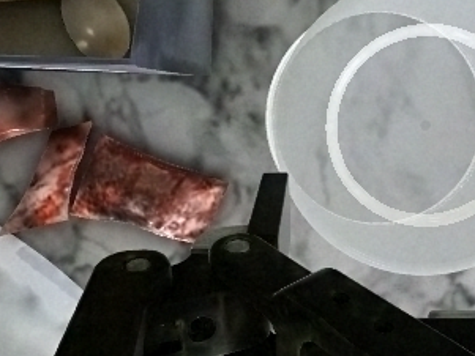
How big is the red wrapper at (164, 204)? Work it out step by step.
True size: about 7.0 cm
Opposite edges: (83, 173), (211, 223)
Size in the image = sqrt((211 - 83)^2 + (223 - 173)^2) = 137 px
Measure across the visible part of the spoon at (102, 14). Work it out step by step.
True size: about 3.3 cm
Opposite edges: (61, 14), (125, 14)
Size in the image = 125 - 61 = 64 px
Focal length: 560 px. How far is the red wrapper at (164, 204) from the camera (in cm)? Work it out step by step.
Depth = focal length * true size / size in the image = 560 * 7.0 / 137 = 28.6 cm
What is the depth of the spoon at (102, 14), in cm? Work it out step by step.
Depth = focal length * true size / size in the image = 560 * 3.3 / 64 = 28.9 cm
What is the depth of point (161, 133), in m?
0.293
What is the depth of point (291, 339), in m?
0.091
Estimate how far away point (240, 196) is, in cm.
29.5
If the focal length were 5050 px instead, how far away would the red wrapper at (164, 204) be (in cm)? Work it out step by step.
Depth = focal length * true size / size in the image = 5050 * 7.0 / 137 = 258.0 cm
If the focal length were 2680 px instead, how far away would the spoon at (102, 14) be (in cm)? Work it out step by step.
Depth = focal length * true size / size in the image = 2680 * 3.3 / 64 = 138.2 cm
